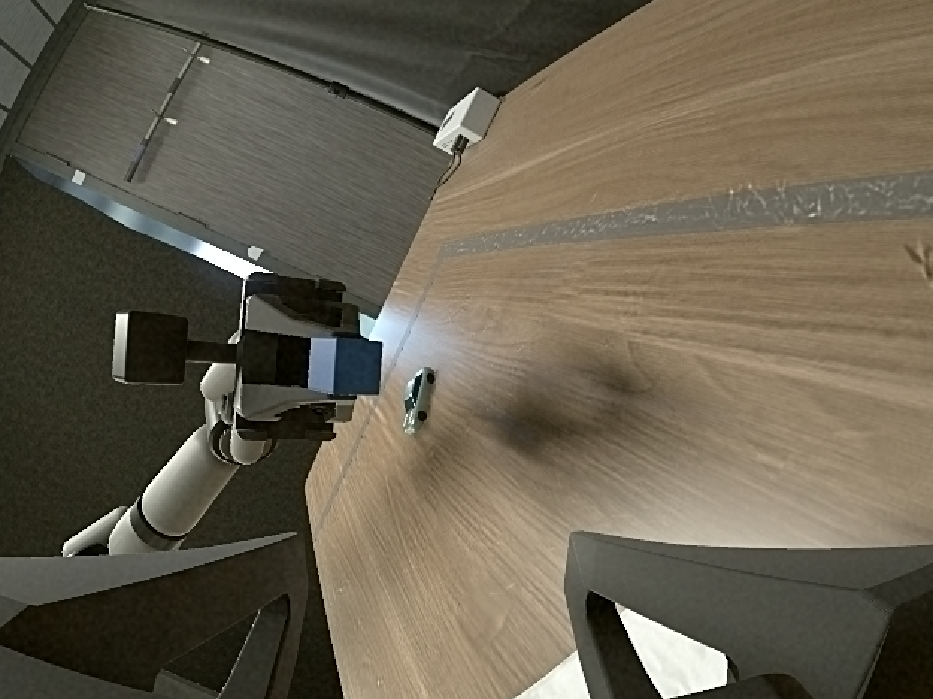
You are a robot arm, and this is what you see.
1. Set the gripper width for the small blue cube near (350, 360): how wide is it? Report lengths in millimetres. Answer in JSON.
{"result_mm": 34}
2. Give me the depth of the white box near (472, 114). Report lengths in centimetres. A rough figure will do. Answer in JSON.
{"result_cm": 75}
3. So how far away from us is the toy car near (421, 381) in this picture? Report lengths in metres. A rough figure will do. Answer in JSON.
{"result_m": 0.54}
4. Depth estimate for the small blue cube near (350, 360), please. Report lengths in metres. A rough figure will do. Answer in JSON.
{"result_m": 0.23}
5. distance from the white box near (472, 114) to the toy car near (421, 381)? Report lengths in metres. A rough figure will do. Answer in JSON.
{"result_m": 0.44}
